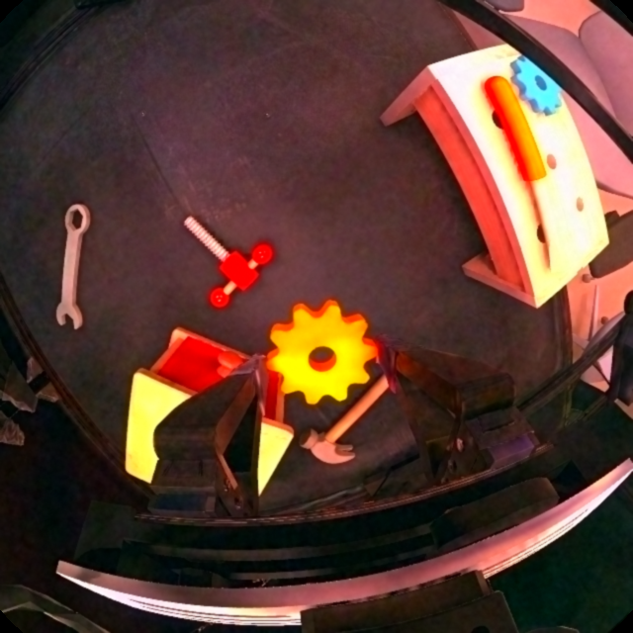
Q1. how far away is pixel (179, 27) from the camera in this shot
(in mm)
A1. Looks like 202 mm.

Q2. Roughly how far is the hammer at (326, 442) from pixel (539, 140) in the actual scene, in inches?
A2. It comes to 15.4 in.

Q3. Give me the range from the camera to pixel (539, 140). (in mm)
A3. It's roughly 157 mm from the lens.

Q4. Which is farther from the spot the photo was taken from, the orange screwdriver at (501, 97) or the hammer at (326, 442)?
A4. That would be the hammer.

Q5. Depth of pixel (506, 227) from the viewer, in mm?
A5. 188 mm.

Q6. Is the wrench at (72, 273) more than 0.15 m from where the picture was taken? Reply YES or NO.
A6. YES

